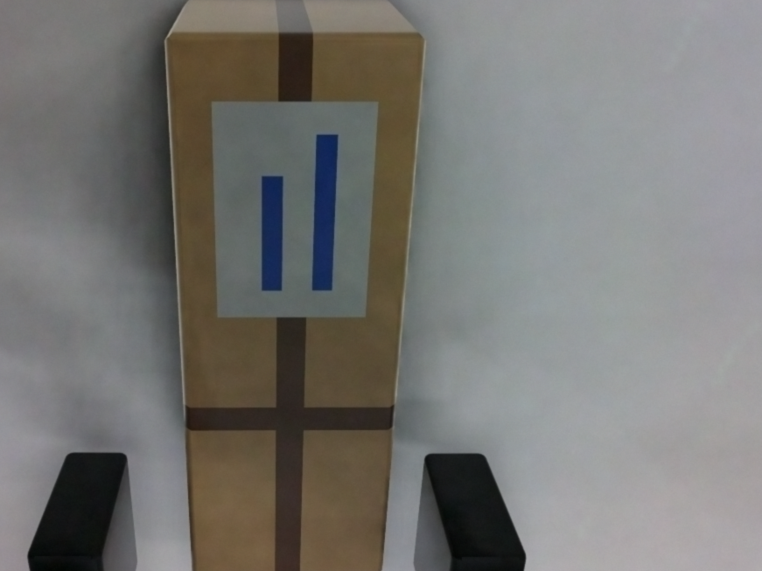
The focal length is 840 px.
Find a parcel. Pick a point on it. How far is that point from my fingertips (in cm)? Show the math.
Where the fingertips would meet: at (274, 526), depth ≈ 10.6 cm
Parcel: at (293, 280), depth ≈ 8.4 cm
Ahead = object depth - fingertip depth = 8.4 - 10.6 = -2.2 cm
Right of the fingertips ≈ 0.2 cm
Down from the fingertips ≈ -3.1 cm
Straight-line distance = sqrt(ahead^2 + right^2 + down^2) = sqrt((-2.2)^2 + 0.2^2 + (-3.1)^2) = 3.8 cm
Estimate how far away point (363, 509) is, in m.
0.10
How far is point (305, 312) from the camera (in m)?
0.09
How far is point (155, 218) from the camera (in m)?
0.11
